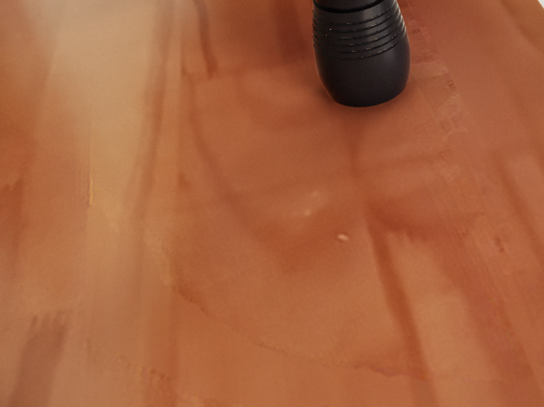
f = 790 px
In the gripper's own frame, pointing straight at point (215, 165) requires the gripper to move down.
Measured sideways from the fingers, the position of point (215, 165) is 5.5 cm left.
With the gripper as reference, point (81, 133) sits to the left.
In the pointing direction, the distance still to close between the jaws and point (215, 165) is 22.8 cm.
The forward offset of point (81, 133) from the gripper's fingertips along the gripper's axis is 26.1 cm.
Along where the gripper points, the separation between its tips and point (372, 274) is 16.5 cm.
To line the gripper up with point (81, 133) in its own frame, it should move 11.6 cm left and 2.8 cm down.
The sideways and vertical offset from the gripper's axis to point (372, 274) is 0.3 cm right and 5.4 cm down.
